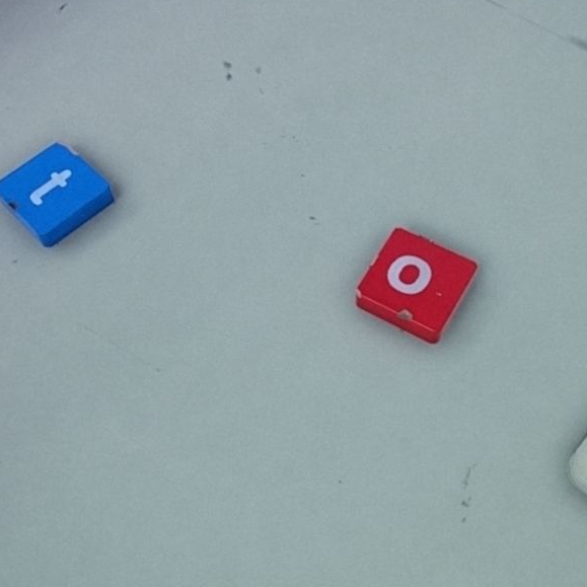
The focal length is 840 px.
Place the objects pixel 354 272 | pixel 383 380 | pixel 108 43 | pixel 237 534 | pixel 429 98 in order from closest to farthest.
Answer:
pixel 237 534, pixel 383 380, pixel 354 272, pixel 429 98, pixel 108 43

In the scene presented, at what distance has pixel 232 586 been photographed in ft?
0.798

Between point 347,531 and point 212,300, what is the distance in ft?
0.299

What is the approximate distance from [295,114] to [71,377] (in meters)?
0.135

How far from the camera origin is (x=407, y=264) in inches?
11.18

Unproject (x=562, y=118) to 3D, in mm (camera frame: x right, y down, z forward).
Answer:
(106, -69, 327)

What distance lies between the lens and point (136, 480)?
0.260 metres

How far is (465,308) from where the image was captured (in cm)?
28.6

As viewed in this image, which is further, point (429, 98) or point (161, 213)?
point (429, 98)

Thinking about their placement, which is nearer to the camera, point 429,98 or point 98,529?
point 98,529

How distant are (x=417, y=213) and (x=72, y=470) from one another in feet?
0.488

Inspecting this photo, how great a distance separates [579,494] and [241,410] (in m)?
0.107

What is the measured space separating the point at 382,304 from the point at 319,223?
1.80 inches

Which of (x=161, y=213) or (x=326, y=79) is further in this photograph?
(x=326, y=79)

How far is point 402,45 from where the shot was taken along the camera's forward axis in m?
0.350

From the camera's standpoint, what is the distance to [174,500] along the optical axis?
10.10 inches

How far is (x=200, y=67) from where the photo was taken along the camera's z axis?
0.347 m

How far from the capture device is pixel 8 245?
30.6 centimetres

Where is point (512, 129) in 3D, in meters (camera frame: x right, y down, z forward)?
(0.085, -0.064, 0.325)

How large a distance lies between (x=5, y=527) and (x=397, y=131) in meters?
0.198

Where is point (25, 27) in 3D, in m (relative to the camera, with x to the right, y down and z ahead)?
(-0.116, -0.115, 0.363)

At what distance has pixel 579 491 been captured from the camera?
0.830ft

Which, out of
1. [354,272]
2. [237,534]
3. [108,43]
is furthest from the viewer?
[108,43]
